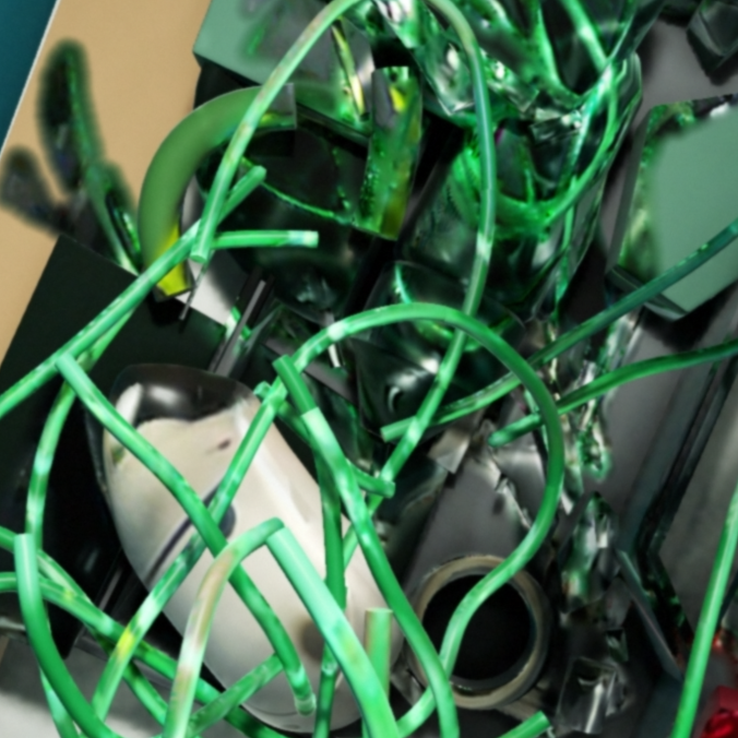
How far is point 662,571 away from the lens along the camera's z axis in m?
0.41

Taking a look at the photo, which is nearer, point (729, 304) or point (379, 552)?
point (379, 552)

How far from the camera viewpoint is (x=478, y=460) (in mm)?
446

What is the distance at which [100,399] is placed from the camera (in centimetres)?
23.2

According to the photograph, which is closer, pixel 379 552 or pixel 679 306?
pixel 379 552

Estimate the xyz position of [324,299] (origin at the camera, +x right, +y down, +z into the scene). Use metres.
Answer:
(-0.014, -0.022, 0.414)

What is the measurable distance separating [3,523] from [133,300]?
16.7 centimetres

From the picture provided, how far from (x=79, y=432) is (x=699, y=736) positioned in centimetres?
21.4

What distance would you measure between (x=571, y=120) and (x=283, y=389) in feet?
0.59

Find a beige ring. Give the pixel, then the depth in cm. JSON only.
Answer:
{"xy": [543, 619], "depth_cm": 41.1}

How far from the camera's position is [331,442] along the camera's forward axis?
23.2cm

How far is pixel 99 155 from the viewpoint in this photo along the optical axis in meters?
0.45

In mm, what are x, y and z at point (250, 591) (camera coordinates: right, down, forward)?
(-22, 41, 233)

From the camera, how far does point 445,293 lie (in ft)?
1.30

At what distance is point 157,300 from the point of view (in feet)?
1.29

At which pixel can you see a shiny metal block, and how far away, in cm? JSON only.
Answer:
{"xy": [587, 675], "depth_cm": 42.4}

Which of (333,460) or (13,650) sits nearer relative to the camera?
(333,460)

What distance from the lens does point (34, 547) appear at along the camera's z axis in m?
0.21

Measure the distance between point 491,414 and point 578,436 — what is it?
3.1cm
